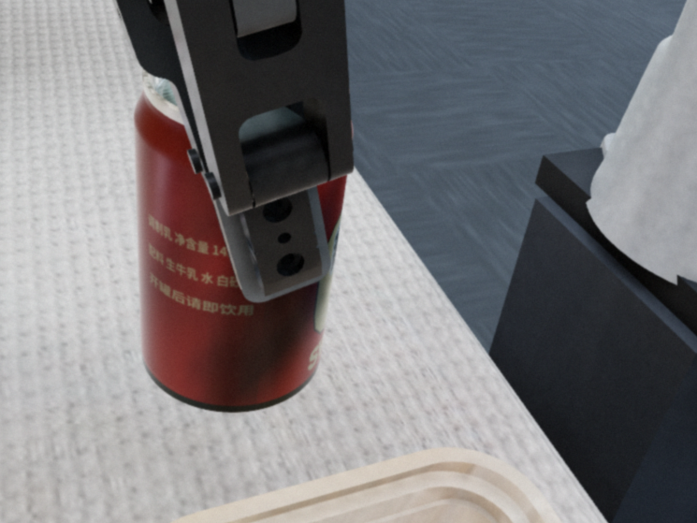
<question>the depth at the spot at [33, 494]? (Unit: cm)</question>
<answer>29.9</answer>
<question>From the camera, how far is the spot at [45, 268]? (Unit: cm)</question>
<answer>39.4</answer>
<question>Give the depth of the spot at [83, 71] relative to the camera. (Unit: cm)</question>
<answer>55.3</answer>
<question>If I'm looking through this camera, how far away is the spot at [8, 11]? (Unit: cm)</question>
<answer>61.1</answer>
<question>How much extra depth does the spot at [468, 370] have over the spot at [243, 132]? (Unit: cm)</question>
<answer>21.6</answer>
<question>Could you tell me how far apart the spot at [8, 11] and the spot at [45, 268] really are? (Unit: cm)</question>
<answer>29.9</answer>
